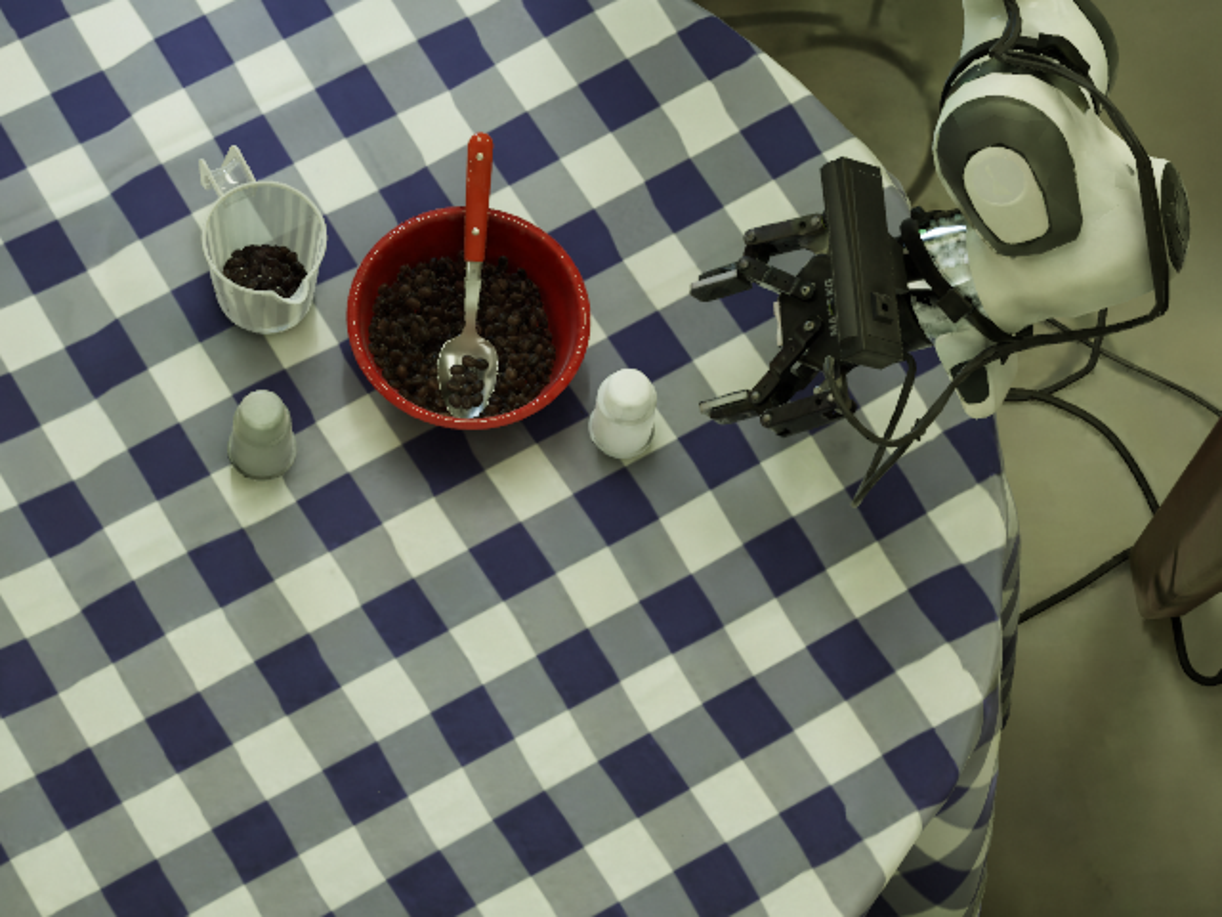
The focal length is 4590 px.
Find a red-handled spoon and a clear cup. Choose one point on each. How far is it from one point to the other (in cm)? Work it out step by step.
Red-handled spoon: pixel (478, 161), depth ≈ 308.7 cm
Clear cup: pixel (262, 218), depth ≈ 310.4 cm
Offset across the image ≈ 15.1 cm
Depth offset = 310.4 − 308.7 = 1.7 cm
Distance = √(offset across the image² + depth offset²) = √(15.1² + 1.7²) = 15.2 cm
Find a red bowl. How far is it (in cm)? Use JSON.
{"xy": [440, 241], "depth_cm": 311.4}
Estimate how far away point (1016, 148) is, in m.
2.821
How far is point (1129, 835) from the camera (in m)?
3.808
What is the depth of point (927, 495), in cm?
310.3
